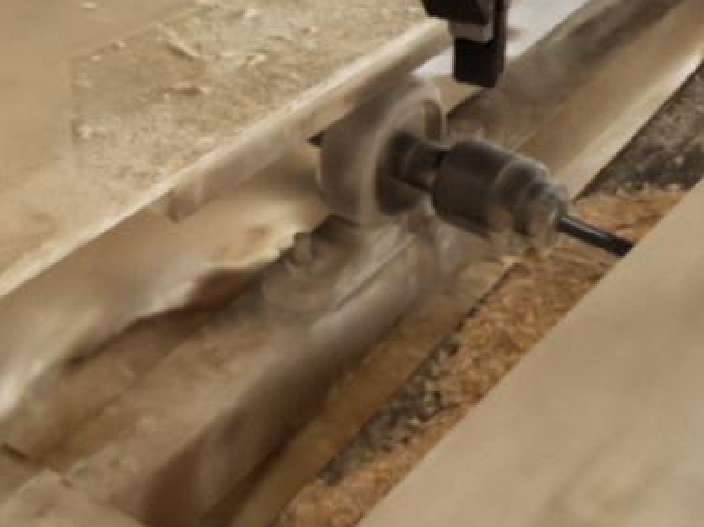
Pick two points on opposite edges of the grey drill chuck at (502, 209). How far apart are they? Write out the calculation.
Actual span: about 5.3 cm
Endpoints: (489, 242), (525, 156)
Apparent span = sqrt((525 - 489)^2 + (242 - 156)^2) = 93 px
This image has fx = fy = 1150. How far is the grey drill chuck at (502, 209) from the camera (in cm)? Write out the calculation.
Distance = focal length * actual span / apparent span = 1150 * 5.3 / 93 = 65.5 cm
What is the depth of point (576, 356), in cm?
55.2
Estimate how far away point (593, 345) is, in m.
0.556
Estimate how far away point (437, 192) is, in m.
0.673
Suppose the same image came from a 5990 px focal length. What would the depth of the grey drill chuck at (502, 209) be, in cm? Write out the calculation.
Distance = focal length * actual span / apparent span = 5990 * 5.3 / 93 = 341.4 cm
